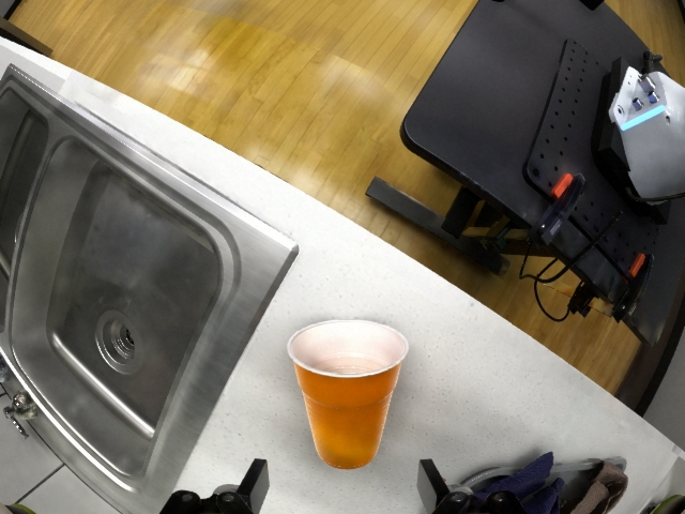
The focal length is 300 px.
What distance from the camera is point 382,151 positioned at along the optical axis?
3.587 ft

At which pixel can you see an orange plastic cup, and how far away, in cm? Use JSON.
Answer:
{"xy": [349, 428], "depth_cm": 19.6}

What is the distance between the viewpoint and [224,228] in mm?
259

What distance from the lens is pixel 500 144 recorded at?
29.9 cm

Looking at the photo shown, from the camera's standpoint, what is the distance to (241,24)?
1.065 metres

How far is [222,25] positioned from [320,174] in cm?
97.2

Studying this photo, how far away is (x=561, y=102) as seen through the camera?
11.16 inches

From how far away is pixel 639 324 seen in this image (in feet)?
1.012

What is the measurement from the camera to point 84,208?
0.373 metres

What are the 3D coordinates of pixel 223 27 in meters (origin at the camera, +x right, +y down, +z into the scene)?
(-0.584, -1.124, 1.065)

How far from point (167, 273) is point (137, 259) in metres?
0.065

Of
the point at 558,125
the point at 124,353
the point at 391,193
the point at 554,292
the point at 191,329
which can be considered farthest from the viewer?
the point at 554,292

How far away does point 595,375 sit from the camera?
3.727 feet

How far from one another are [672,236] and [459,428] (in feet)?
1.764

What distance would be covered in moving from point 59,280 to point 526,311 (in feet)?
5.059

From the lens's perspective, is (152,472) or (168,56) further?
(168,56)

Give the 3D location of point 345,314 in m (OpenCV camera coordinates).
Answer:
(0.002, 0.052, 0.265)

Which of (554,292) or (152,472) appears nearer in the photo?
(152,472)
